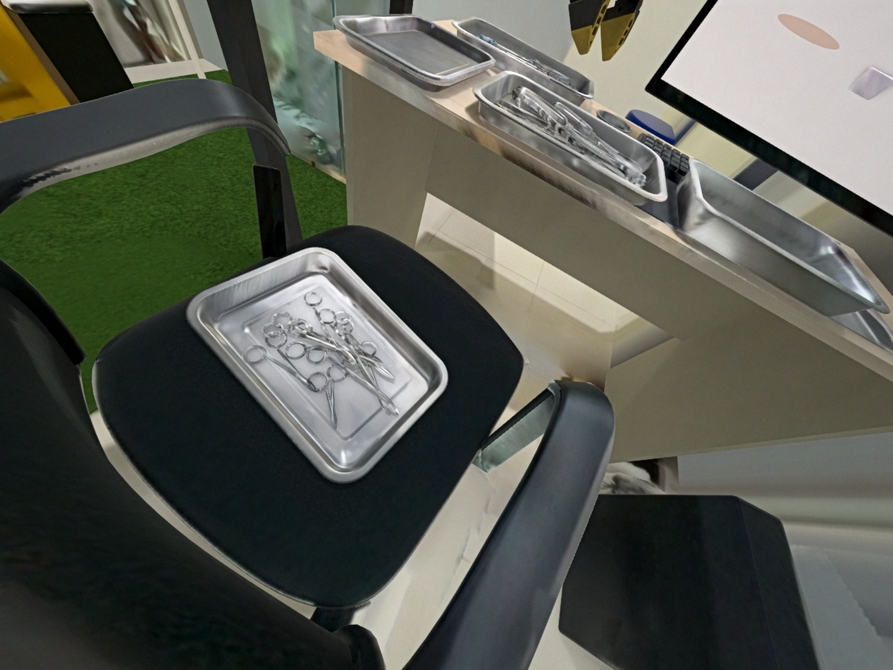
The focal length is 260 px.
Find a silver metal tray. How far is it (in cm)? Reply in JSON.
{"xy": [424, 45], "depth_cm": 47.4}
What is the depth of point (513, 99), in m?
0.465
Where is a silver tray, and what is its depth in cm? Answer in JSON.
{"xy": [763, 252], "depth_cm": 36.0}
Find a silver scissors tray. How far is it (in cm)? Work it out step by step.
Location: (248, 296)
Edges: (242, 274), (401, 437)
Apparent size = √((401 − 242)² + (437 − 274)²) = 228 px
Real size ≈ 31.9 cm
Depth = focal length × real size ÷ apparent size = 260 × 31.9 ÷ 228 = 36.4 cm
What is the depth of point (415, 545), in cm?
32.8
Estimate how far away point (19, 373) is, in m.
0.201
